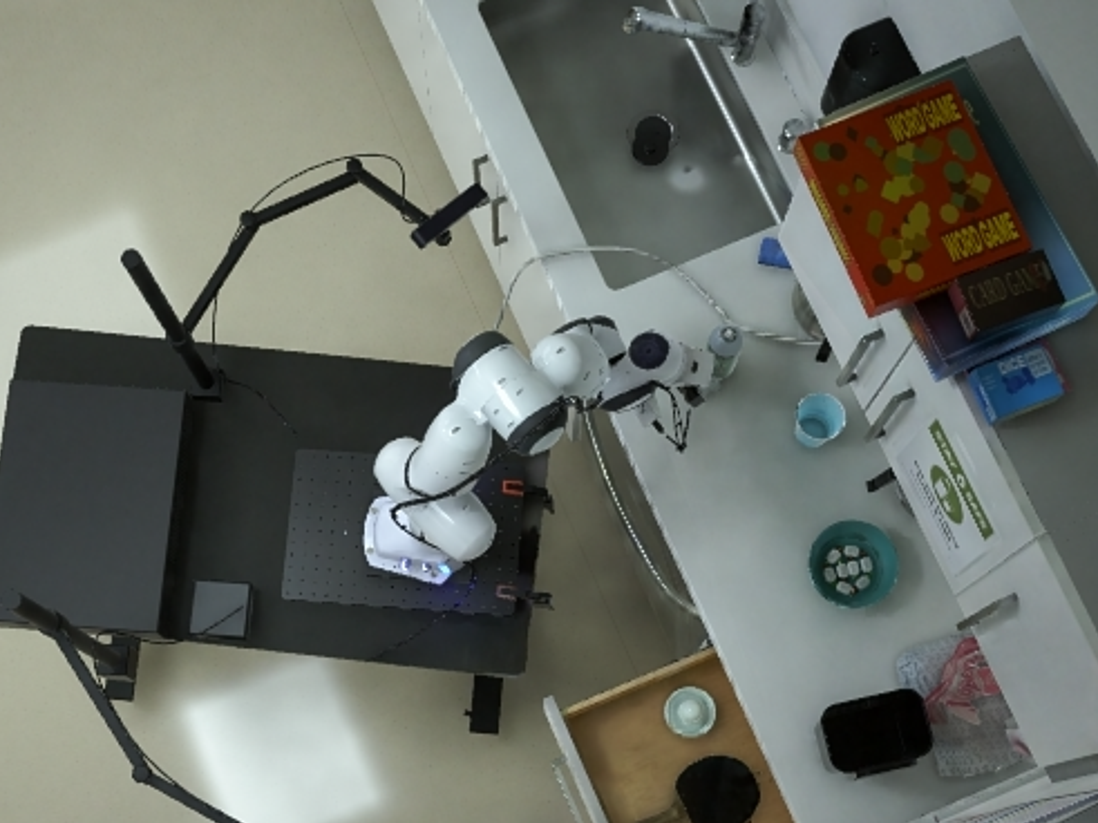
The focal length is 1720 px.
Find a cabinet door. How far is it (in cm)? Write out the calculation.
Pixel: (1047, 672)
Opposite edges: (995, 565), (1089, 755)
Size in pixels = √((1089 − 995)² + (755 − 565)²) = 212 px
True size ≈ 30.6 cm
Distance = focal length × true size ÷ size in pixels = 1720 × 30.6 ÷ 212 = 248.3 cm
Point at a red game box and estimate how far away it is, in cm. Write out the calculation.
Pixel: (902, 206)
Opposite edges: (871, 109), (950, 283)
Size in pixels = √((950 − 871)² + (283 − 109)²) = 191 px
True size ≈ 27.2 cm
Distance = focal length × true size ÷ size in pixels = 1720 × 27.2 ÷ 191 = 244.9 cm
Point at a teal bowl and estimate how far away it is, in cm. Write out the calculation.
Pixel: (826, 540)
Opposite edges: (854, 518), (854, 607)
Size in pixels = 607 − 518 = 89 px
True size ≈ 17.0 cm
Distance = focal length × true size ÷ size in pixels = 1720 × 17.0 ÷ 89 = 328.5 cm
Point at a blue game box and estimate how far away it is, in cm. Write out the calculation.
Pixel: (991, 381)
Opposite edges: (977, 400), (1053, 369)
Size in pixels = √((1053 − 977)² + (400 − 369)²) = 82 px
True size ≈ 10.7 cm
Distance = focal length × true size ÷ size in pixels = 1720 × 10.7 ÷ 82 = 224.4 cm
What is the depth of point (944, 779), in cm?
322.9
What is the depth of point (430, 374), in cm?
345.9
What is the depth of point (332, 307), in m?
4.40
